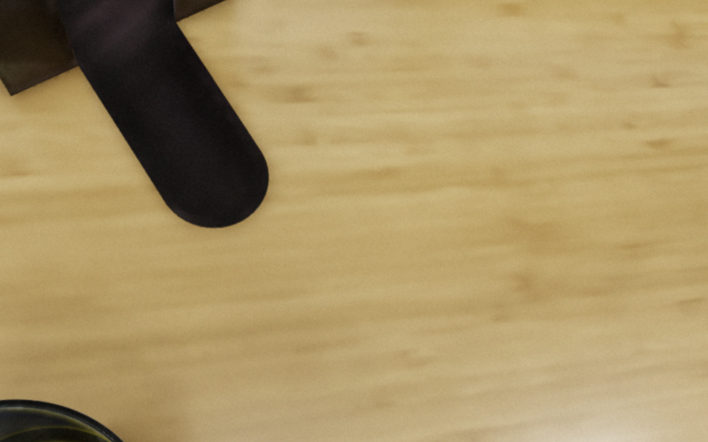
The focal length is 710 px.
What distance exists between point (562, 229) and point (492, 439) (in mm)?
111

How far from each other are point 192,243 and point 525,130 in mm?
180

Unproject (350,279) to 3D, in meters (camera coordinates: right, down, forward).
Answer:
(-0.002, 0.027, 0.331)

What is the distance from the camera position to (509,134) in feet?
1.22

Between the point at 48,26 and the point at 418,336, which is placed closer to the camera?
the point at 48,26

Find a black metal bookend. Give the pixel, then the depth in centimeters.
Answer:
[152, 97], 33.8 centimeters

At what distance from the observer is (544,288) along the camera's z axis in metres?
0.35

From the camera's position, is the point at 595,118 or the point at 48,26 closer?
the point at 48,26

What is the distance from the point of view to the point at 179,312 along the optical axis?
312 millimetres

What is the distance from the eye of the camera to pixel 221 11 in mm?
361

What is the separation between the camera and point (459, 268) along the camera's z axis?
1.126 feet

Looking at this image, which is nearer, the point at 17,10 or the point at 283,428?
the point at 17,10

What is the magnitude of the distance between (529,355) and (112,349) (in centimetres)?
19.0

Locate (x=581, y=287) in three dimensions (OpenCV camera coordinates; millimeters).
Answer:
(113, 33, 352)

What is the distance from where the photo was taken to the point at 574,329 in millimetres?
345

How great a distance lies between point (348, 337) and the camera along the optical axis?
32.3 cm

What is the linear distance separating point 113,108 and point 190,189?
54 millimetres

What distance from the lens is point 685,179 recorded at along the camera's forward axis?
0.38 meters
